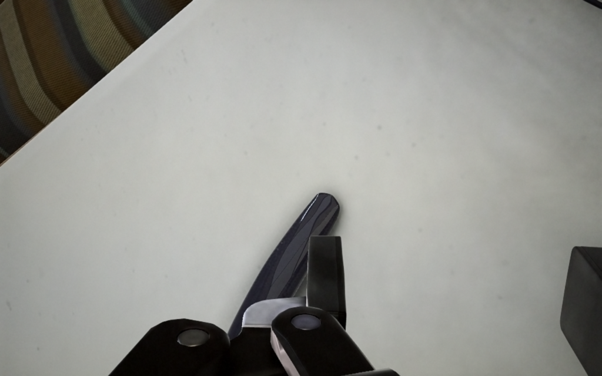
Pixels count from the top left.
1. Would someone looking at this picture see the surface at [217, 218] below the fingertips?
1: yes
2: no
2: no
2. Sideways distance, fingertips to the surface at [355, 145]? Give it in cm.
Left: 1.6 centimeters
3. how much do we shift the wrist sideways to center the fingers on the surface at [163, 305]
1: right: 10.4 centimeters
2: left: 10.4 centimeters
2: left: 10.4 centimeters
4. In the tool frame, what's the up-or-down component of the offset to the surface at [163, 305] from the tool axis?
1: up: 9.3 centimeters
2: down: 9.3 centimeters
2: down: 9.3 centimeters
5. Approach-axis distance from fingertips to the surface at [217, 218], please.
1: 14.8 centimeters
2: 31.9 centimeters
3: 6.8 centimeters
1: 14.8 centimeters
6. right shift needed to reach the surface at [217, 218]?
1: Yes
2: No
2: No
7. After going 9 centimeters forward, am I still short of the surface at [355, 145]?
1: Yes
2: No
1: Yes
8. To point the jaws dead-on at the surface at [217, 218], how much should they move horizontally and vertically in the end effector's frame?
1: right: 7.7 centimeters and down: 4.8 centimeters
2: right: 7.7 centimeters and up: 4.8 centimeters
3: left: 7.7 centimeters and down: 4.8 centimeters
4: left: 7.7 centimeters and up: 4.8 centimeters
3: left: 7.7 centimeters and down: 4.8 centimeters
